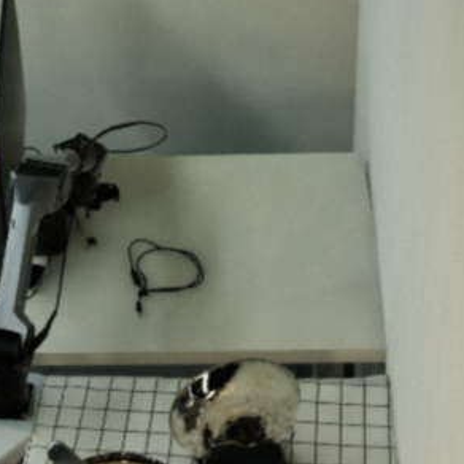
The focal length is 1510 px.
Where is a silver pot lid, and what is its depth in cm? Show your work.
Position in the image: (202, 412)
Edges: (176, 440), (296, 380)
Span in pixels = √((296 - 176)² + (440 - 380)²) = 134 px
Real span ≈ 21.2 cm
Depth = focal length × real span / span in pixels = 1510 × 21.2 / 134 = 238.9 cm
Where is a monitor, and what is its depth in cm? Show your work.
Position in the image: (11, 83)
Edges: (0, 257), (14, 4)
Span in pixels = √((14 - 0)² + (257 - 4)²) = 253 px
Real span ≈ 49.7 cm
Depth = focal length × real span / span in pixels = 1510 × 49.7 / 253 = 296.6 cm
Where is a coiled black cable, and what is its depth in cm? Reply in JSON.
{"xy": [166, 290], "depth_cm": 281.4}
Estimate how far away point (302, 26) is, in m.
3.48
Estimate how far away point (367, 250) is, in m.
2.88
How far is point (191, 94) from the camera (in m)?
3.62
